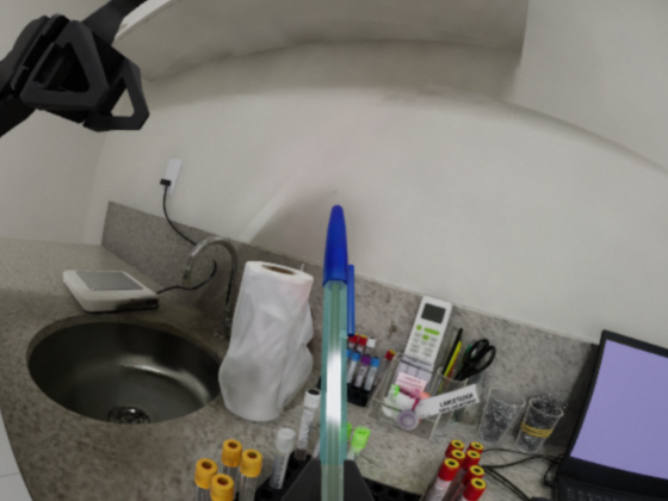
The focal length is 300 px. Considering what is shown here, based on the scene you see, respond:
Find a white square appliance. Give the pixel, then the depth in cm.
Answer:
(110,284), 57.5 cm

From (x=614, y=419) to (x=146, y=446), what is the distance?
62.9cm

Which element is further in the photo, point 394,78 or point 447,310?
point 394,78

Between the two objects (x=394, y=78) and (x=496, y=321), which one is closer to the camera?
(x=496, y=321)

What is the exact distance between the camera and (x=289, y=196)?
647 millimetres

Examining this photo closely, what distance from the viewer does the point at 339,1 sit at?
0.48 meters

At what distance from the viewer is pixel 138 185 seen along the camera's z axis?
0.94m

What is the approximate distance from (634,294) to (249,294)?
0.64 metres

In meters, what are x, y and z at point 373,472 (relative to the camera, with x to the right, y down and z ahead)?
(0.046, 0.268, 0.292)

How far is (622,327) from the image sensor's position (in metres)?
0.35

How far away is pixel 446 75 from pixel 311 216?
0.41m

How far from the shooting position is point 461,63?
0.51m

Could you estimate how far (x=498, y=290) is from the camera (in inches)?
18.12

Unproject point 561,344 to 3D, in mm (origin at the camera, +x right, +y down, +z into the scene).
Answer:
(381, 155, 388)

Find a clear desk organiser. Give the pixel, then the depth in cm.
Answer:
(413, 425), 38.8 cm

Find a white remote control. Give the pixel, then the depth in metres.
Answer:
(419, 338), 0.470 metres

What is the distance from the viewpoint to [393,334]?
515 mm

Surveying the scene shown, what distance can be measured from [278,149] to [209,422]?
0.57 metres

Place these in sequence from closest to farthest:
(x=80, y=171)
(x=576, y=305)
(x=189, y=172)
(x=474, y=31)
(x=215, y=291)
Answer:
(x=576, y=305)
(x=474, y=31)
(x=215, y=291)
(x=189, y=172)
(x=80, y=171)

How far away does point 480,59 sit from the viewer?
48.8 cm
